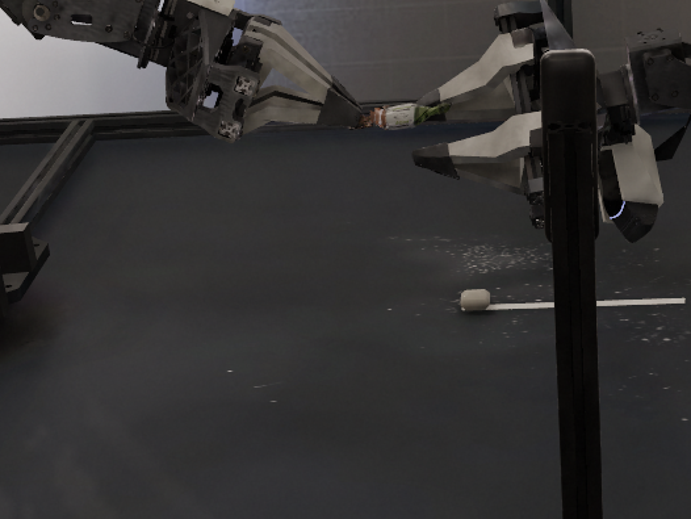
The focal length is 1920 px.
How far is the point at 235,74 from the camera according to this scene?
117.4 cm

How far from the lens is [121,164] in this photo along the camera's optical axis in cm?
165.1

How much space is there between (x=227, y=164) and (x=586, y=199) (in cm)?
76.4

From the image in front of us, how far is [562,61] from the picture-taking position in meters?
0.903

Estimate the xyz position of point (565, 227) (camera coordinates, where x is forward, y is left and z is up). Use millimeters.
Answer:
(903, -103, 15)

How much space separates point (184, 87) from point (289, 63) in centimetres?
6.8

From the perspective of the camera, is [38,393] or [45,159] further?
[45,159]

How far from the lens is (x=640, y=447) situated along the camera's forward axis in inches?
42.98

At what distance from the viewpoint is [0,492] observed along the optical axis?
1.097 meters

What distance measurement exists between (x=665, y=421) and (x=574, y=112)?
279 mm

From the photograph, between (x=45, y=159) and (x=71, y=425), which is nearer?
(x=71, y=425)

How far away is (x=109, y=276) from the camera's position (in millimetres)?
1404

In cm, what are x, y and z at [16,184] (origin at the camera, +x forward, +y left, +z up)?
(162.3, 27.9, 6.3)

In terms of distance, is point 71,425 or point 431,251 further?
point 431,251

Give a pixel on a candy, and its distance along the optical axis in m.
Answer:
(418, 112), 1.245 m

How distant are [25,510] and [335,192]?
1.751 feet

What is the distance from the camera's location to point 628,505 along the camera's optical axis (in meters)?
1.030

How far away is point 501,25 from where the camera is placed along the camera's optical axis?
127.8cm
